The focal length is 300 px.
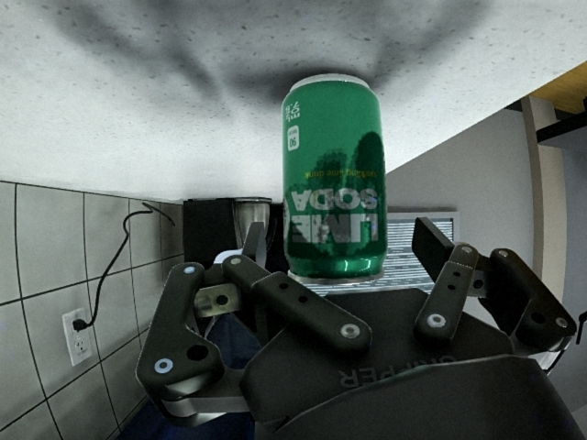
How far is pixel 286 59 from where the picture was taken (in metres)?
0.126

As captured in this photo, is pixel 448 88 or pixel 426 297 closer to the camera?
pixel 426 297

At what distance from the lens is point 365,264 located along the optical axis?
138 millimetres

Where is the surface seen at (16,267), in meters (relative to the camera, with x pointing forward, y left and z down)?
(0.346, 0.472, 0.080)

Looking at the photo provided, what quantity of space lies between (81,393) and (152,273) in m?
0.474

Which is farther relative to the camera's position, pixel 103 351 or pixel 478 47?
pixel 103 351

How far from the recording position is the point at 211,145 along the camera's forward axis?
27.9 centimetres

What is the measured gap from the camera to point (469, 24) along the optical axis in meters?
0.085

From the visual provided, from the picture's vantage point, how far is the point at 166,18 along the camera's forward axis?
0.086 m

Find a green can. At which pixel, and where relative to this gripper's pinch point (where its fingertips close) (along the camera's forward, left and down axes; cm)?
[342,154], offset (-3.9, 0.4, -3.3)

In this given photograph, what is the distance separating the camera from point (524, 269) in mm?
97

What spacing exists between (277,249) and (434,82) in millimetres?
1061

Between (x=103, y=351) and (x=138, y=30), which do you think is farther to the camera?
(x=103, y=351)

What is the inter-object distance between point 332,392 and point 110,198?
2.529ft

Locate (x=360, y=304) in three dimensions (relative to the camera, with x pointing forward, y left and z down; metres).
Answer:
(0.092, -0.022, 0.028)

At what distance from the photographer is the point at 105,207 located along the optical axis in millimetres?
637

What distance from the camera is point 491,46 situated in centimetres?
9.7

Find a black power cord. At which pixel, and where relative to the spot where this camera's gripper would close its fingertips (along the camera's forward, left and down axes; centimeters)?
[78, 323], offset (30.3, 47.0, 21.0)

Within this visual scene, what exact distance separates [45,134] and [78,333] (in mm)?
505
